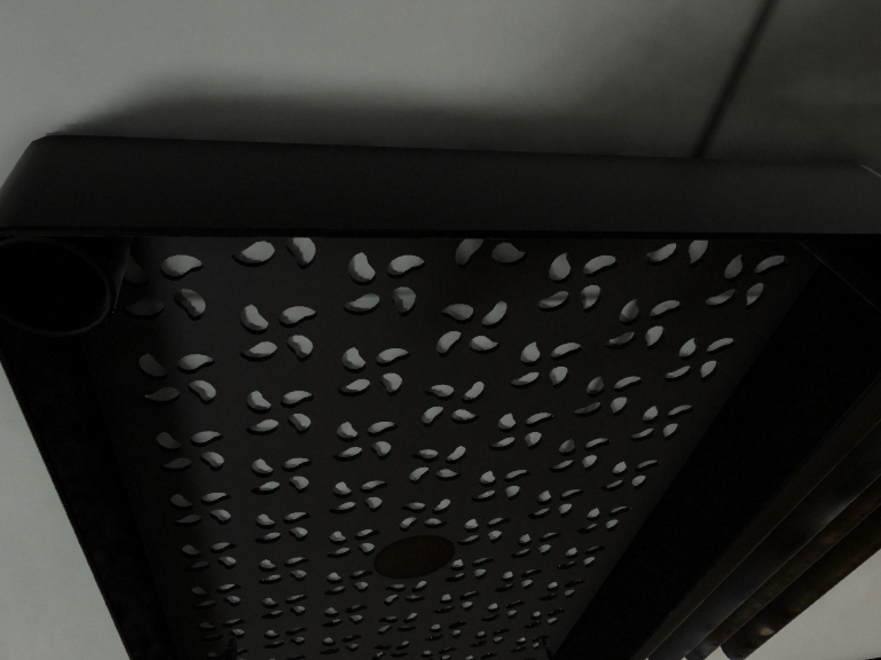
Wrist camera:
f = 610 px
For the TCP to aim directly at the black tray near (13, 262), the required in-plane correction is 0.070 m left and 0.075 m up.
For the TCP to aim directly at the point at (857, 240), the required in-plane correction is 0.101 m right and 0.075 m up.
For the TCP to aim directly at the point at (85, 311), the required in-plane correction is 0.058 m left and 0.066 m up.
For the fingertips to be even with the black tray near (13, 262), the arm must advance 0.018 m.
